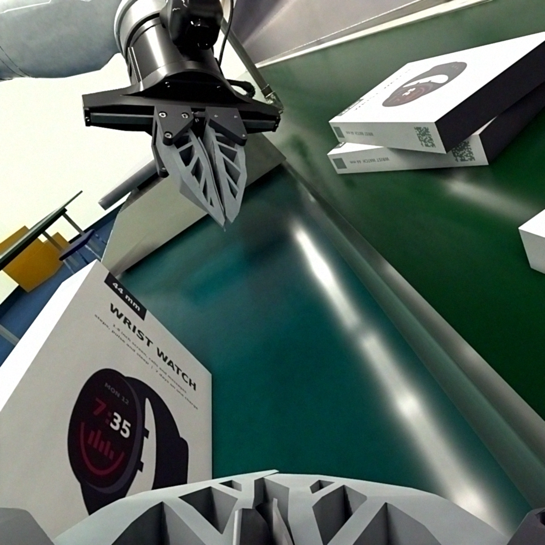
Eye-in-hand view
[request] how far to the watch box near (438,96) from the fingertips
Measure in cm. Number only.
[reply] 27.7
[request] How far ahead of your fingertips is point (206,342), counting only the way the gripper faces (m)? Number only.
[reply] 0.189
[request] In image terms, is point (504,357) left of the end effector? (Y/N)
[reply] N.
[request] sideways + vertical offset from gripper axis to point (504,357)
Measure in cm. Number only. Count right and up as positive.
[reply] [9.0, 3.0]
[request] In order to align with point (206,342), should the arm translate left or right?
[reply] left
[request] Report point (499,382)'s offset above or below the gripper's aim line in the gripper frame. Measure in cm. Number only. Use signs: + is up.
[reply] 2.1
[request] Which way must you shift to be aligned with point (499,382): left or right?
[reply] right
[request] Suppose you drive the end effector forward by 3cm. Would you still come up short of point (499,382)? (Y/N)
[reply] Y.
